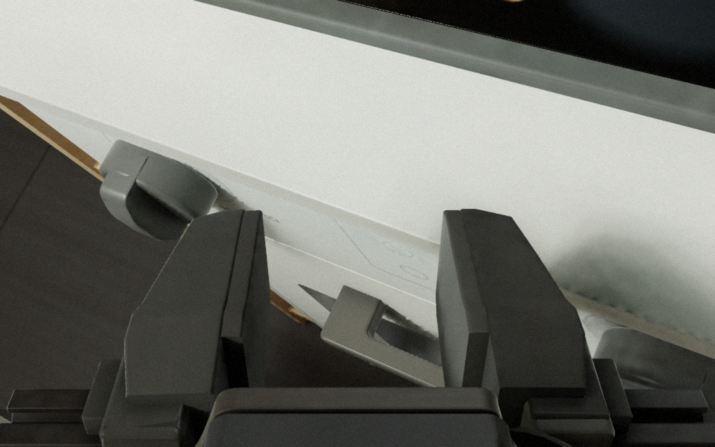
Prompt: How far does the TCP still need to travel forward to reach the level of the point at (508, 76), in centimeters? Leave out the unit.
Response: 5.5

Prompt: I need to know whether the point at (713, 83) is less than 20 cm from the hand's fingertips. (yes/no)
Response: Yes.

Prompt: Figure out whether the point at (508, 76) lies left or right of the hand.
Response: right

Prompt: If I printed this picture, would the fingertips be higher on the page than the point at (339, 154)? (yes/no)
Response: No.

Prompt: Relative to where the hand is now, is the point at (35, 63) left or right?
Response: left

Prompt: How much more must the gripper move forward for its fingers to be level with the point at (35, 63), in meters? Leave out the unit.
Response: 0.097

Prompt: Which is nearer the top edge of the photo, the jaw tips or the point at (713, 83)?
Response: The point at (713, 83).

